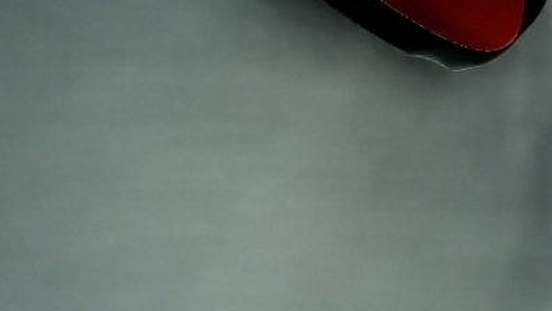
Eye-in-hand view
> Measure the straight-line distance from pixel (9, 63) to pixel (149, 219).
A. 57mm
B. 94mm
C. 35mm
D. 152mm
C
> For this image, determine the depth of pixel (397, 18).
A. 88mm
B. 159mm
B
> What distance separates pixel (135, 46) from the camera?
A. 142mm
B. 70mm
A
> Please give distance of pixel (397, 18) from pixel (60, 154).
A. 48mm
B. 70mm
B
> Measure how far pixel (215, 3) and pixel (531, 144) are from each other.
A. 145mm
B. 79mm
B
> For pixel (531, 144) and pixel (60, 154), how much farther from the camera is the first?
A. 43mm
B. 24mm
A
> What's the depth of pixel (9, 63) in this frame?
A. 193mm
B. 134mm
B
